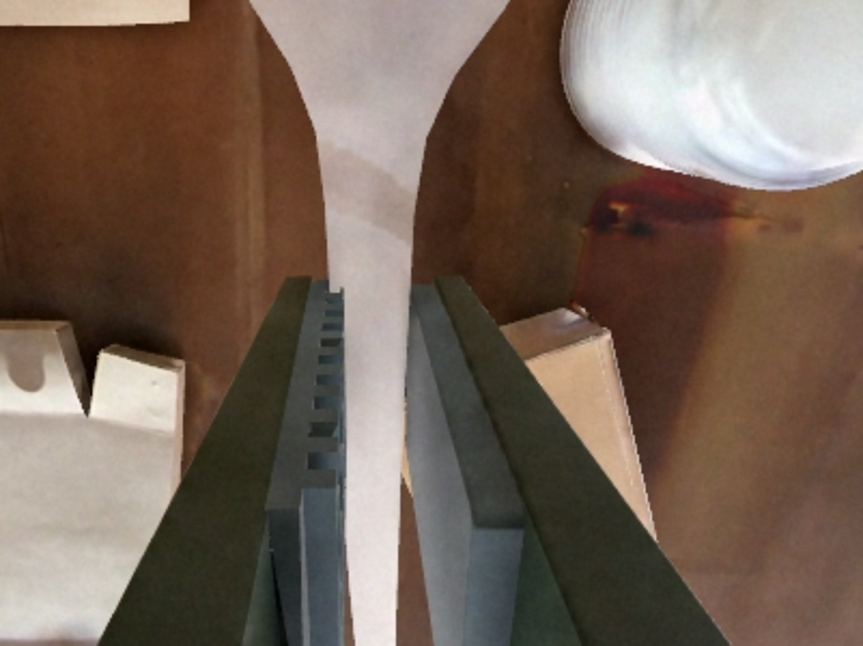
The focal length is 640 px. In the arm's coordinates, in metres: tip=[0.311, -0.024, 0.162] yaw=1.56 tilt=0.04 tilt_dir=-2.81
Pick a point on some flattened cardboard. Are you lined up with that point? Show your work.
Flattened cardboard: pixel (18, 530)
Where the gripper would land: (364, 182)
Offset right in the image ≈ -0.183 m
Offset up in the image ≈ -0.175 m
Image right, in the arm's axes = (cos(yaw), sin(yaw)) = (cos(1.56), sin(1.56)) = (0.011, 1.000)
Image up, in the arm's axes = (-sin(yaw), cos(yaw)) = (-1.000, 0.011)
Move = offset right · image right + offset up · image up = -0.183 · (0.011, 1.000) + (-0.175) · (-1.000, 0.011) = (0.173, -0.185) m
Target = tip + move = (0.311, -0.024) + (0.173, -0.185) = (0.484, -0.209) m
Distance to move = √(0.173² + (-0.185)²) = 0.253 m
Lined up (within 0.02 m)? 0.253 ≥ 0.02, so no
